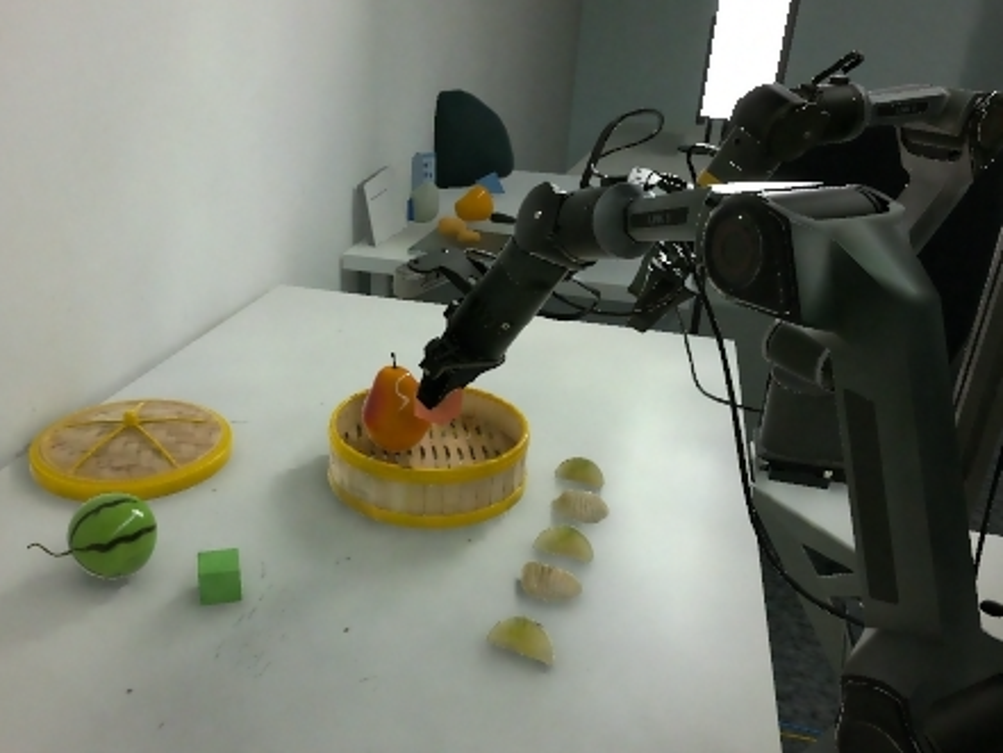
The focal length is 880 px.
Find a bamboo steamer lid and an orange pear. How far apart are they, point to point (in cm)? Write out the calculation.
Bamboo steamer lid: at (146, 469), depth ≈ 92.2 cm
Orange pear: at (385, 419), depth ≈ 93.8 cm
Offset in the image plane ≈ 25.6 cm
Depth offset = 93.8 − 92.2 = 1.6 cm
Straight-line distance = √(offset in the image plane² + depth offset²) = √(25.6² + 1.6²) = 25.6 cm
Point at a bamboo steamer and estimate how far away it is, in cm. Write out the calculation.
Position in the image: (426, 487)
Opposite edges: (329, 458), (527, 458)
Size in pixels = 527 − 329 = 198 px
Real size ≈ 20.7 cm
Depth = focal length × real size / size in pixels = 880 × 20.7 / 198 = 92.0 cm
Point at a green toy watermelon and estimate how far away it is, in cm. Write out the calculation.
Position in the image: (119, 547)
Opposite edges: (76, 511), (125, 575)
Size in pixels = √((125 − 76)² + (575 − 511)²) = 81 px
Real size ≈ 6.9 cm
Depth = focal length × real size / size in pixels = 880 × 6.9 / 81 = 75.0 cm
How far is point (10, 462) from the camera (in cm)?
97.4
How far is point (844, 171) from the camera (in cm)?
174.1
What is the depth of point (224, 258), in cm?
138.0
